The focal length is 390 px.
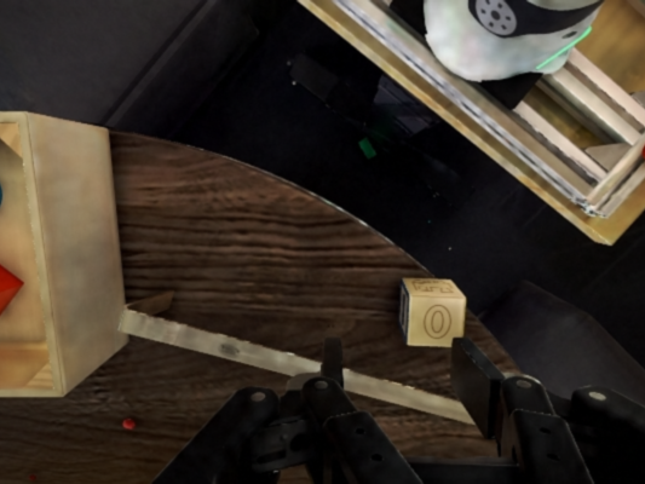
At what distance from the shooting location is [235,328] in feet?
0.805

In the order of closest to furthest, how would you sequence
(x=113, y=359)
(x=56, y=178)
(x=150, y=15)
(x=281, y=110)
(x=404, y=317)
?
(x=56, y=178) < (x=404, y=317) < (x=113, y=359) < (x=150, y=15) < (x=281, y=110)

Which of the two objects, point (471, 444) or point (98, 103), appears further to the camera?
point (98, 103)

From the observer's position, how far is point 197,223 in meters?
0.235

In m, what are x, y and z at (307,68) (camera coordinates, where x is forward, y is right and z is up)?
(1.099, -0.041, 0.489)

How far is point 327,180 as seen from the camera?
123.9 cm

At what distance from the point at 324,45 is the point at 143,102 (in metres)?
0.563

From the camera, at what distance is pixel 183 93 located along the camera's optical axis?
1.042 meters

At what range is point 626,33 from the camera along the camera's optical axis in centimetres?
43.7

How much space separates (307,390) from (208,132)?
122.3 centimetres

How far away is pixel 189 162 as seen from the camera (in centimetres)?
23.0

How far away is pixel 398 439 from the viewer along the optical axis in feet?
0.836

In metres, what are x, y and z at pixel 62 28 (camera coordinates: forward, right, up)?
(0.834, -0.552, 0.453)

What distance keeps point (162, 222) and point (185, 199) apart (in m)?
0.020

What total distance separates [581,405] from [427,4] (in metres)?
0.401

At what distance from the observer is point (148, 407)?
25.6 cm

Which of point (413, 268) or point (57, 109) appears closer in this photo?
point (413, 268)
